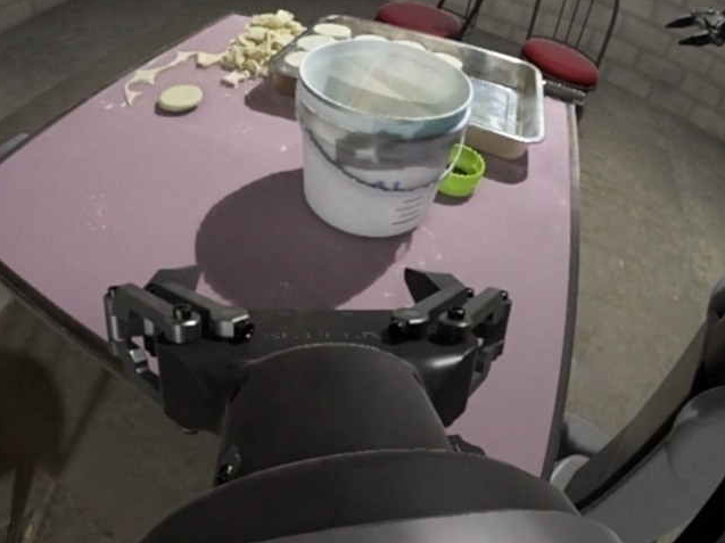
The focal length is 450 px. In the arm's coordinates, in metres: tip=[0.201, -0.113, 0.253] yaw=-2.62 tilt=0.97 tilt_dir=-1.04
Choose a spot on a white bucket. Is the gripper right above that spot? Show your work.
White bucket: at (387, 163)
Spot straight below the gripper: (293, 410)
Error right in the image ≈ 0.095 m
Error up in the image ≈ 0.208 m
Image right, in the arm's axes = (cos(yaw), sin(yaw)) = (cos(-2.62), sin(-2.62)) = (-0.867, -0.498)
Image up, in the arm's axes = (-sin(yaw), cos(yaw)) = (0.498, -0.867)
Move = error right × image right + error up × image up = 0.095 × (-0.867, -0.498) + 0.208 × (0.498, -0.867) = (0.021, -0.228) m
New position = tip + move = (0.201, -0.113) + (0.021, -0.228) = (0.222, -0.341) m
Length of the move = √(0.021² + (-0.228)²) = 0.229 m
Lined up (within 0.02 m)? 0.229 ≥ 0.02, so no
